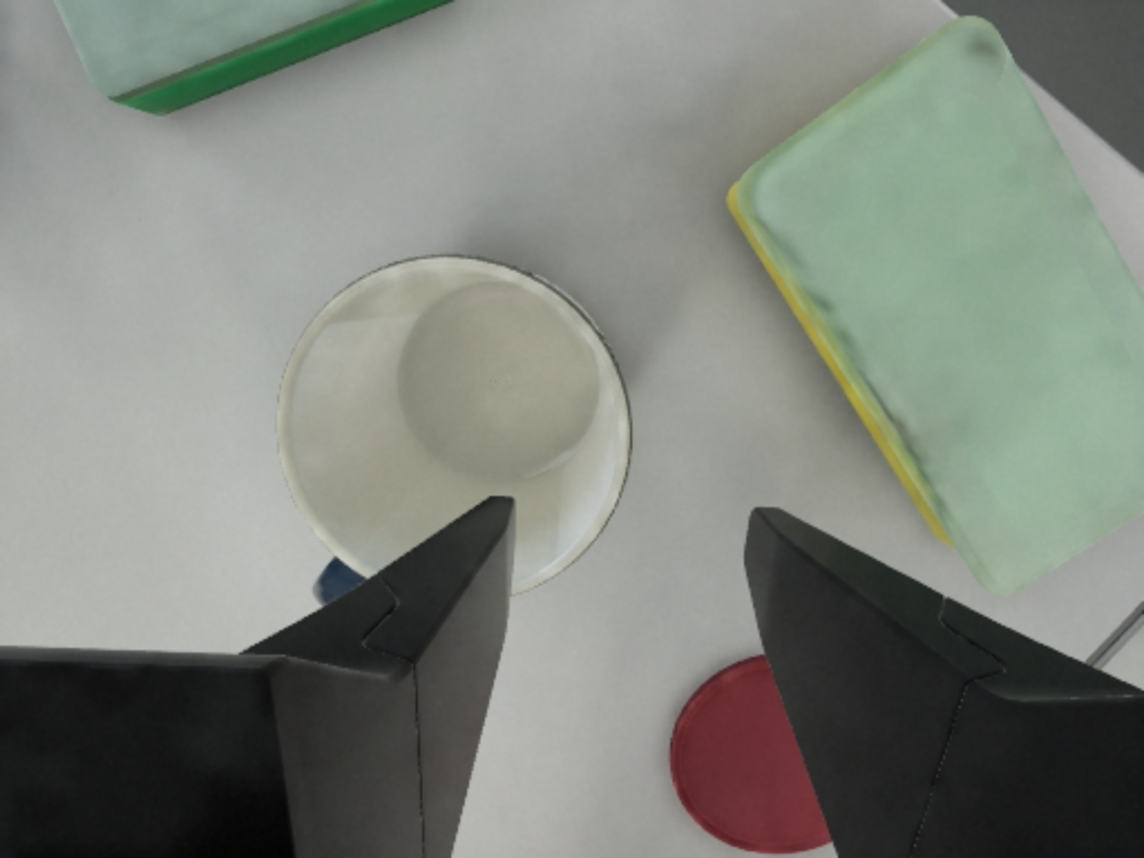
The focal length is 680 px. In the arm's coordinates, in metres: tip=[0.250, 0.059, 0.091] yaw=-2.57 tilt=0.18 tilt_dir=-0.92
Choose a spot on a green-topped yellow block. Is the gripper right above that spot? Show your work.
Green-topped yellow block: pixel (876, 195)
Where the gripper would land: (617, 472)
Offset right in the picture ≈ 0.073 m
Offset up in the picture ≈ 0.069 m
Picture right, in the arm's axes = (cos(yaw), sin(yaw)) = (cos(-2.57), sin(-2.57)) = (-0.841, -0.541)
Picture up, in the arm's axes = (-sin(yaw), cos(yaw)) = (0.541, -0.841)
Move = offset right × picture right + offset up × picture up = 0.073 × (-0.841, -0.541) + 0.069 × (0.541, -0.841) = (-0.024, -0.098) m
New position = tip + move = (0.250, 0.059) + (-0.024, -0.098) = (0.226, -0.039) m
Length of the move = √((-0.024)² + (-0.098)²) = 0.101 m
Lined up (within 0.02 m)? 0.101 ≥ 0.02, so no
